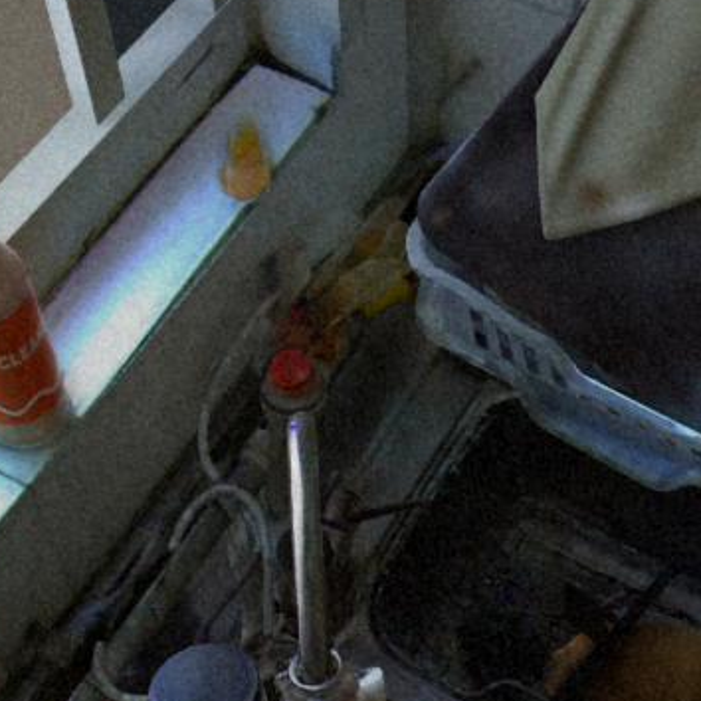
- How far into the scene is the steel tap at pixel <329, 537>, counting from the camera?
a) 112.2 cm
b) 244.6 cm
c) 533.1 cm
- a) 112.2 cm
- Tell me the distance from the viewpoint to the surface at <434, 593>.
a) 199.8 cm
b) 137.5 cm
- b) 137.5 cm
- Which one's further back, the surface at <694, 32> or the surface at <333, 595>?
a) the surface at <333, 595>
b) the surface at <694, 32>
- a) the surface at <333, 595>
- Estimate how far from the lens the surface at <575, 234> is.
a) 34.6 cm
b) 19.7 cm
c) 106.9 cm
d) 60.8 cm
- c) 106.9 cm
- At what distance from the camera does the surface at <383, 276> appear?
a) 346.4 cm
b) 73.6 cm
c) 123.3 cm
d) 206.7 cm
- c) 123.3 cm
